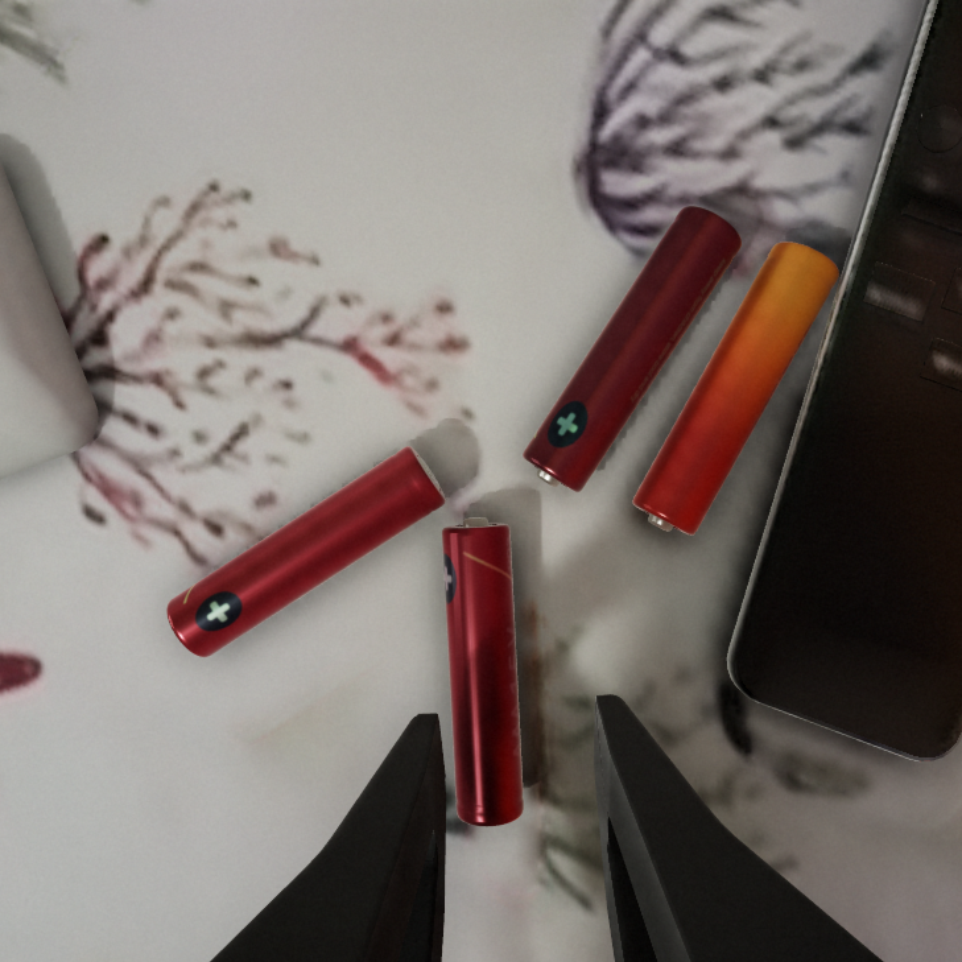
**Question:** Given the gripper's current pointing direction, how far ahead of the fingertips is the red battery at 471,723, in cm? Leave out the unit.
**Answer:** 0.7

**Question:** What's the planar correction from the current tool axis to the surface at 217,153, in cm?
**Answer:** 4.5 left / 6.5 up

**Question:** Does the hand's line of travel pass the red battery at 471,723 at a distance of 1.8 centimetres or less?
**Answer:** yes

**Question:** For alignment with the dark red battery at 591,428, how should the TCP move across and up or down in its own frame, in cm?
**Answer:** 1.0 right / 3.4 up

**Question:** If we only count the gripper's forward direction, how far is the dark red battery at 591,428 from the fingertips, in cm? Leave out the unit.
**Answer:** 2.6

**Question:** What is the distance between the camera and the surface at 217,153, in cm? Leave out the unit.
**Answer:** 13.1

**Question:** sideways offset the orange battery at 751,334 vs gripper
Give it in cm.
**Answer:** 3.3 right

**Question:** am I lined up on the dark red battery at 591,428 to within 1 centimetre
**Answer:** no

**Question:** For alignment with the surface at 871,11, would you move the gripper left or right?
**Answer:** right

